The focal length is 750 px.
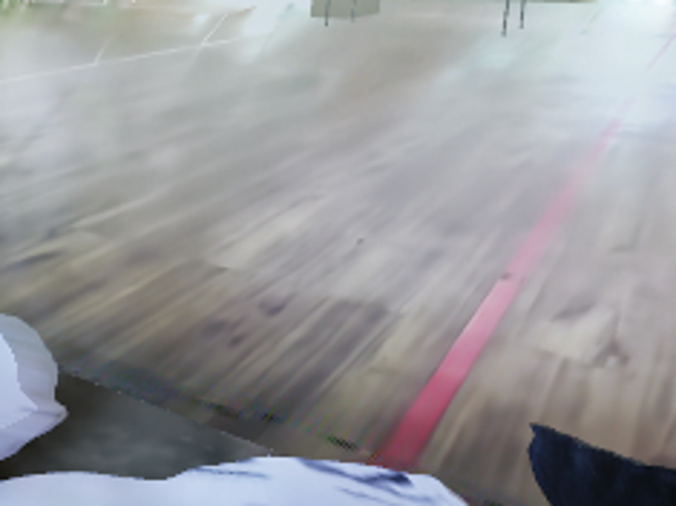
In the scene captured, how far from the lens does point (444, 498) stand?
0.42 m

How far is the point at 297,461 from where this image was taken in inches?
16.62

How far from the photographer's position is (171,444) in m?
0.49

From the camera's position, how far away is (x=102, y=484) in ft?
1.41

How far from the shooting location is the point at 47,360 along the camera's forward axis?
0.47 metres

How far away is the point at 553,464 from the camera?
0.12 m

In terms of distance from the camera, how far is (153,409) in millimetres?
522

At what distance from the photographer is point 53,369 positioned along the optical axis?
0.47m

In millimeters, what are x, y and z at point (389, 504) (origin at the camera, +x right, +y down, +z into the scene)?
(23, 129, 410)

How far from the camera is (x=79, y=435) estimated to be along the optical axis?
487 mm
